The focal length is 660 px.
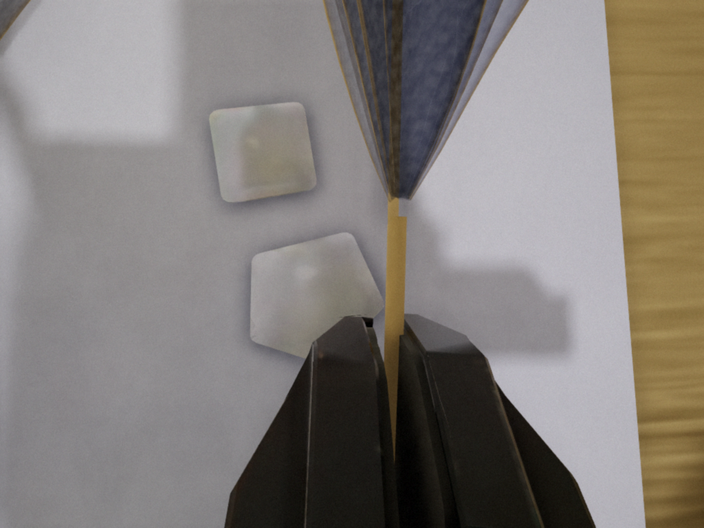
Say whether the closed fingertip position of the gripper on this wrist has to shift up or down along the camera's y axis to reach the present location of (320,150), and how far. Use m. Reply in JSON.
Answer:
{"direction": "up", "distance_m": 0.038}

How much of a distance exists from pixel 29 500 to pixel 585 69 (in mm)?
166

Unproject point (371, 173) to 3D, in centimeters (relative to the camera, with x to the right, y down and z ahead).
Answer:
(0.5, -2.2, 15.8)

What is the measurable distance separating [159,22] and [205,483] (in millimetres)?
109

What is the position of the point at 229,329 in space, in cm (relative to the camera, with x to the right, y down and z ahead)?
(-2.8, 1.5, 15.1)

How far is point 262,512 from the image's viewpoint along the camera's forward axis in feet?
0.211

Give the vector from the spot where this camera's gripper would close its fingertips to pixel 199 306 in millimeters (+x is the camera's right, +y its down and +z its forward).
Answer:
(-41, 0, 43)

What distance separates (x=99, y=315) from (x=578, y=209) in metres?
0.117

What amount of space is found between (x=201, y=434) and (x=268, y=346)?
0.025 m

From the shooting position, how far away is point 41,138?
0.499 feet

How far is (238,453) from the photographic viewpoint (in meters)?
0.149

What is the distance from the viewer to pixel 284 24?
0.524 feet

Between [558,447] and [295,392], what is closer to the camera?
[295,392]

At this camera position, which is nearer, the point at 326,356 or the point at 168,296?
the point at 326,356

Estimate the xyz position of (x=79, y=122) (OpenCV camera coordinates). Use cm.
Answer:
(-6.4, -3.3, 15.3)

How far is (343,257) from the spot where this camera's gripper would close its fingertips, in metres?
0.046

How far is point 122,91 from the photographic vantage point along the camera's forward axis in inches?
6.09

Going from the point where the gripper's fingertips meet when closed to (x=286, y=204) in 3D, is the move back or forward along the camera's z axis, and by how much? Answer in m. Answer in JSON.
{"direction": "forward", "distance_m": 0.047}

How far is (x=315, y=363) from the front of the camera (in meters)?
0.076

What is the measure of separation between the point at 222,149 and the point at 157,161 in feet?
0.052

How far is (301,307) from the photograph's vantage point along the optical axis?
0.150 meters

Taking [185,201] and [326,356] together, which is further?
[185,201]

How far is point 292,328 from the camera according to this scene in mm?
149

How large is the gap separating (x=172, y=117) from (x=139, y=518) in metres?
0.092

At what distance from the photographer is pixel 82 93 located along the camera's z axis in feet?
0.505
